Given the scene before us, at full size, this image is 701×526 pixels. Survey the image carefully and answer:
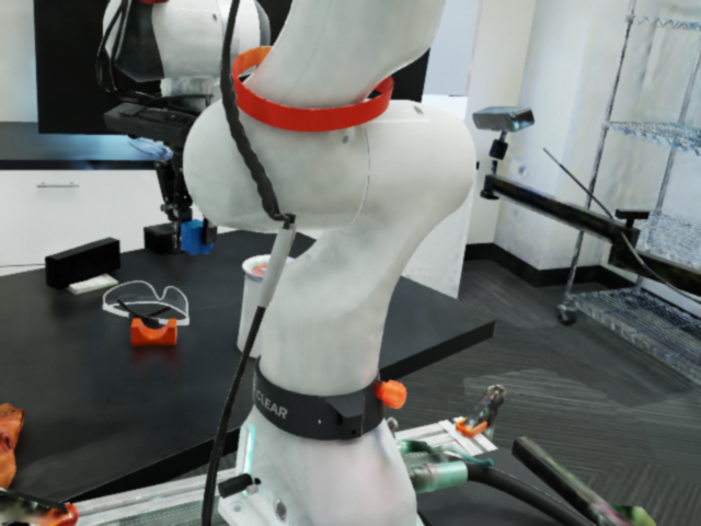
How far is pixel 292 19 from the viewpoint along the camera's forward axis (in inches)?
20.79

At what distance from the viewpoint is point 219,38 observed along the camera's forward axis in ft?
2.600

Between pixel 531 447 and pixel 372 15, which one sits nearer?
pixel 372 15

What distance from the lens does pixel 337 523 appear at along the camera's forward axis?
60.0cm

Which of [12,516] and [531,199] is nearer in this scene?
[12,516]

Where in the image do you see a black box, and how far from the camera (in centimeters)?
(79, 263), 118.1 centimeters

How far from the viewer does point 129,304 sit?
3.779 ft

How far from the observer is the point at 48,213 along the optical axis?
240.6 cm

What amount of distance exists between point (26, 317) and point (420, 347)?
0.588 meters

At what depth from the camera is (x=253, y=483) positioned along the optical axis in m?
0.678

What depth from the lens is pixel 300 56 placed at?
0.521m

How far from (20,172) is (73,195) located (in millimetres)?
178

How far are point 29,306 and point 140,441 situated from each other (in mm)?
416

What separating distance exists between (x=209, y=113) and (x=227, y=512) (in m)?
0.368

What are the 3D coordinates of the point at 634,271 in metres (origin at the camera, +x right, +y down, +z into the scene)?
(0.390, 0.011, 0.996)

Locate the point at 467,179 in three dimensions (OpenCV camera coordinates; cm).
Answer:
(10.0, -7.2, 62.3)

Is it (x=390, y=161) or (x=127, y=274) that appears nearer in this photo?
(x=390, y=161)

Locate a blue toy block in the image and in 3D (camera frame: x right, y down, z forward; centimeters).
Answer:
(188,244), at (-22.2, -2.5, 99.7)

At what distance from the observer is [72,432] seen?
82.2 cm

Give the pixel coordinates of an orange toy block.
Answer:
(168, 333)

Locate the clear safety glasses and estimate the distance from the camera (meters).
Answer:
(171, 295), 1.141 meters
